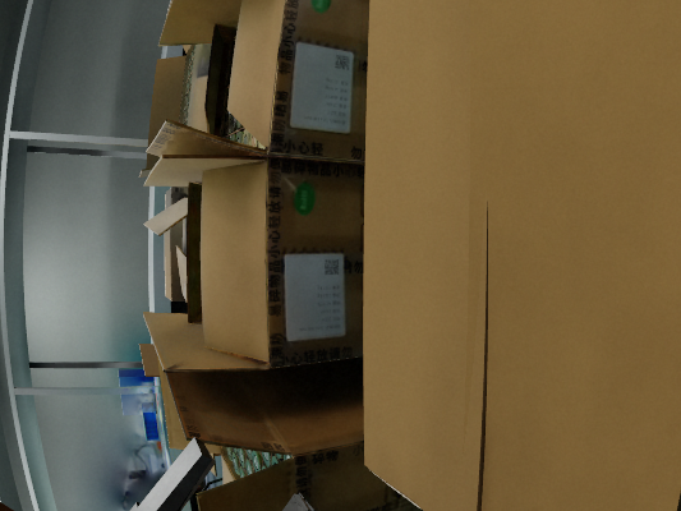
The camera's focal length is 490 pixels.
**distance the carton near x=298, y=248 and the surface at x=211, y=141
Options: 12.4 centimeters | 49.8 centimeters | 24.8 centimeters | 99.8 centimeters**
12.4 centimeters

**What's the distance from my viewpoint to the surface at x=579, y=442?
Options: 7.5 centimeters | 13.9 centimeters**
13.9 centimeters

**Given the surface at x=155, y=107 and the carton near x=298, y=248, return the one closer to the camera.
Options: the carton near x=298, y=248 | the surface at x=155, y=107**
the carton near x=298, y=248

